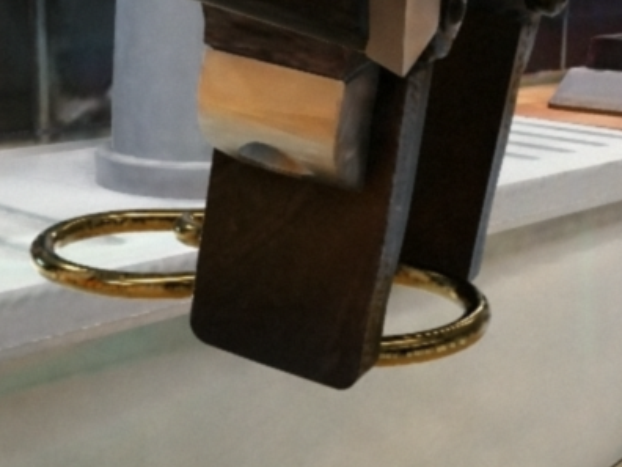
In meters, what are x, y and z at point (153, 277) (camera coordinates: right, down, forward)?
(-0.021, 0.006, 0.176)

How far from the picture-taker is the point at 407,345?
156 millimetres

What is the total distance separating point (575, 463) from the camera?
38.4cm

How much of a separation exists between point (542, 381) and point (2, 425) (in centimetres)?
17.7

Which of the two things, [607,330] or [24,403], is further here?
[607,330]

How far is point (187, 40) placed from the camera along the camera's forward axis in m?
0.29

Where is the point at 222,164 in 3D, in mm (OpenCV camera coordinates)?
(-10, -8, 148)

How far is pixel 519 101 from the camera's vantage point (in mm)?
488

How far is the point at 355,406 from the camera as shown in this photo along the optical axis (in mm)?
305

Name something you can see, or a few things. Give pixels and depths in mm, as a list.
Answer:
- gold hook (52, 268): 180 mm

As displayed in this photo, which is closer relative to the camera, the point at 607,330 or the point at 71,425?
the point at 71,425

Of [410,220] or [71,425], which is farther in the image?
[71,425]

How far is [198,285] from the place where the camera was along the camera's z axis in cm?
15.3

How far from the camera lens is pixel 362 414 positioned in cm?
30.7

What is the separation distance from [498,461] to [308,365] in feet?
0.70

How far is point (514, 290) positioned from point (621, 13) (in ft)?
0.89

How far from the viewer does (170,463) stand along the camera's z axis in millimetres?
264
